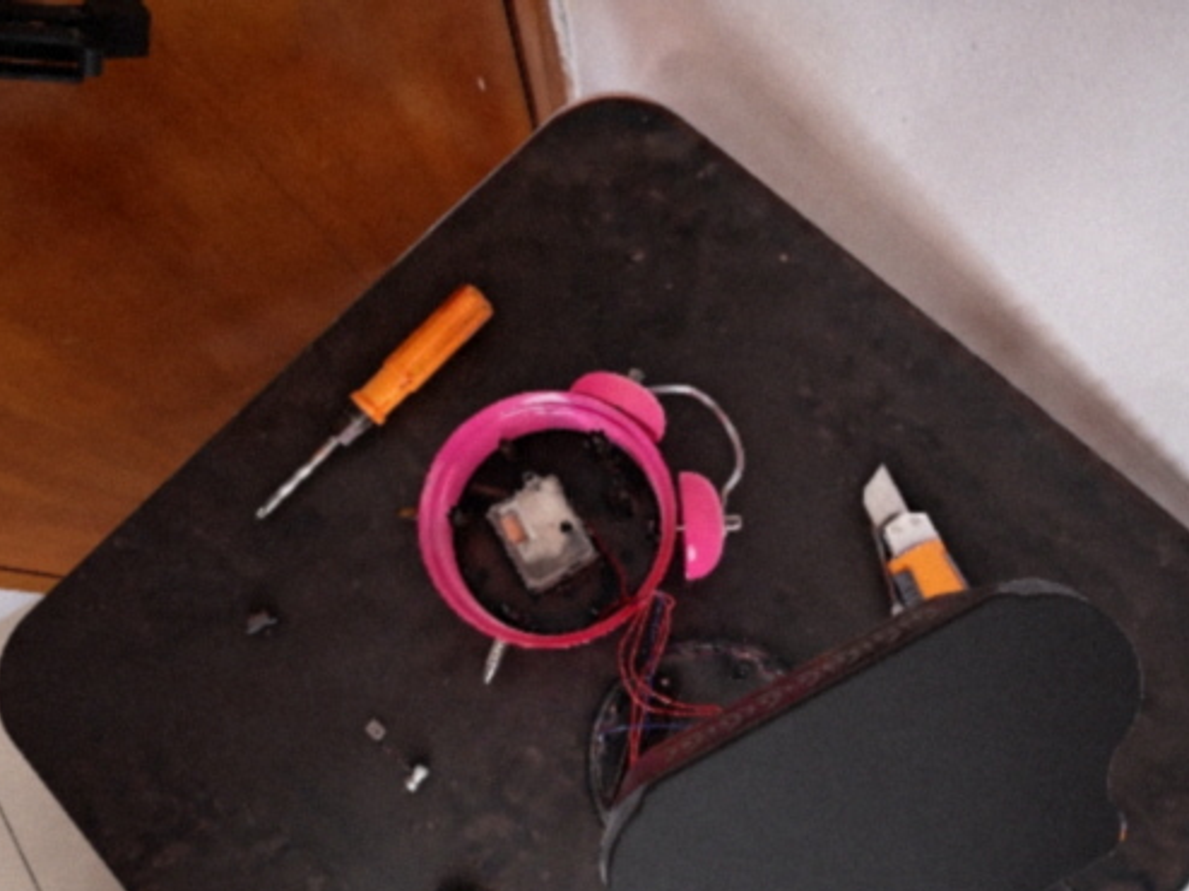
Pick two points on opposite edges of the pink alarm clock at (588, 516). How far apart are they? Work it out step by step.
Actual size ≈ 11.2 cm
Edge pixels: (523, 395), (638, 608)
Size in the image = √((638 - 523)² + (608 - 395)²) = 242 px
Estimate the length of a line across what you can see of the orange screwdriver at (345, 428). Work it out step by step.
Actual size ≈ 16.5 cm
Edge pixels: (255, 519), (480, 294)
Size in the image = √((480 - 255)² + (519 - 294)²) = 318 px
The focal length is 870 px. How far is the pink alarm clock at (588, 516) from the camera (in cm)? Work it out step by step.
Distance = focal length · actual size / size in the image = 870 · 11.2 / 242 = 40.3 cm
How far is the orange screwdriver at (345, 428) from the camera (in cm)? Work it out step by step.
Distance = focal length · actual size / size in the image = 870 · 16.5 / 318 = 45.1 cm
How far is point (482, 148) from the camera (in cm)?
89.1
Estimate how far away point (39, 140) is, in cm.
61.2
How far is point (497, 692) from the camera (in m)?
0.429
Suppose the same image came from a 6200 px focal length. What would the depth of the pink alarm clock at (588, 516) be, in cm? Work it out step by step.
Distance = focal length · actual size / size in the image = 6200 · 11.2 / 242 = 286.9 cm
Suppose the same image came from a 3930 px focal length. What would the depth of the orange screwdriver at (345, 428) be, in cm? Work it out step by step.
Distance = focal length · actual size / size in the image = 3930 · 16.5 / 318 = 203.9 cm
